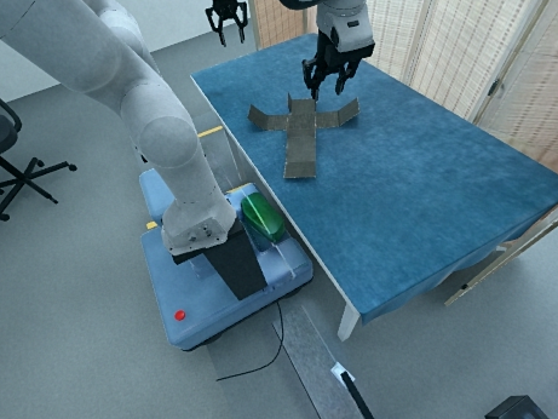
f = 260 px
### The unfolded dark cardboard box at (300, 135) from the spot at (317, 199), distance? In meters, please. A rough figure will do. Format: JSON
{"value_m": 0.30}

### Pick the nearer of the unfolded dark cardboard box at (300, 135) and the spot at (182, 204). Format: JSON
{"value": "spot at (182, 204)"}

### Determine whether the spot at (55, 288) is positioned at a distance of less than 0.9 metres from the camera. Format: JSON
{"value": false}

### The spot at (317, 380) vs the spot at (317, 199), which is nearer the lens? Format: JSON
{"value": "spot at (317, 199)"}

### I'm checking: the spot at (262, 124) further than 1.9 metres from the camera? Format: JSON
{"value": false}

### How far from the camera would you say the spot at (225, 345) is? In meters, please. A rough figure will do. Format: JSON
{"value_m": 1.21}

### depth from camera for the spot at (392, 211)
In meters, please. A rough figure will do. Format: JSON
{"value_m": 0.73}

